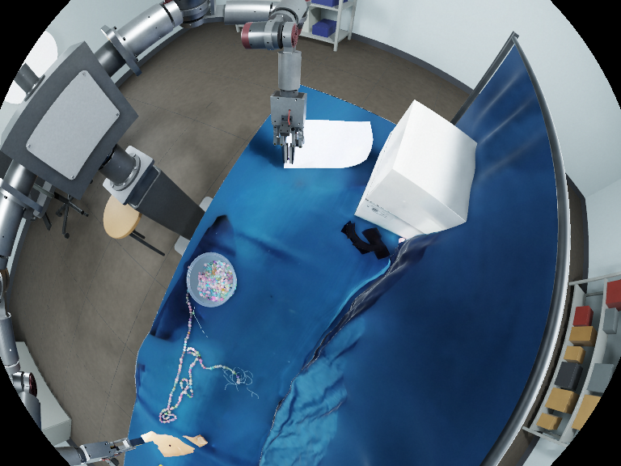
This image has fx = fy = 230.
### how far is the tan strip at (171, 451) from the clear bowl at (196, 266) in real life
699 mm

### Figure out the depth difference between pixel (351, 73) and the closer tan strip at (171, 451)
1423 mm

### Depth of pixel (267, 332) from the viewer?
573 mm

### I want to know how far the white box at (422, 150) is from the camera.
431 mm

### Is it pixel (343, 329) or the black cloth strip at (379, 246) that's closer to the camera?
pixel (343, 329)

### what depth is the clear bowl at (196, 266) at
564 mm

